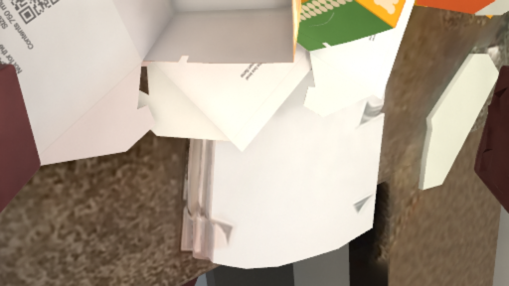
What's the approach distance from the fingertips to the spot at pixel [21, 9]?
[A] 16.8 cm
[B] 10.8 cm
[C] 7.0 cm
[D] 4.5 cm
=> A
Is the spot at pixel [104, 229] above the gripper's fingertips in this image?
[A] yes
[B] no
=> B
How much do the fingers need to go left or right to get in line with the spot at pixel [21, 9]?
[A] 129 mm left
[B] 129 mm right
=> A
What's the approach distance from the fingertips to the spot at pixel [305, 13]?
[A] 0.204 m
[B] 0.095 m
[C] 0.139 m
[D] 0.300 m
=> D
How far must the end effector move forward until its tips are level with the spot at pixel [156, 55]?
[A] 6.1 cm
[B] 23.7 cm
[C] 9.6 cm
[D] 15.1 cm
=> B
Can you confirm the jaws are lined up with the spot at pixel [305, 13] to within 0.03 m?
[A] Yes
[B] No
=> B
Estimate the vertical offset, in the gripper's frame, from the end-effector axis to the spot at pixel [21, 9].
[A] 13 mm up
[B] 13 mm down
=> B
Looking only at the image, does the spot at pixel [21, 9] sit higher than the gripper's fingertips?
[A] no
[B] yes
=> B
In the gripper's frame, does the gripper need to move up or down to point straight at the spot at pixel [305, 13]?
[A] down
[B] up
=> A
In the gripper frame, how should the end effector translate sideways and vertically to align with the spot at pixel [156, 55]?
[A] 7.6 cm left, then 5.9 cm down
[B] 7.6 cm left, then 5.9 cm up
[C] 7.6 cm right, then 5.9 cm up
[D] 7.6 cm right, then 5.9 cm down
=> A
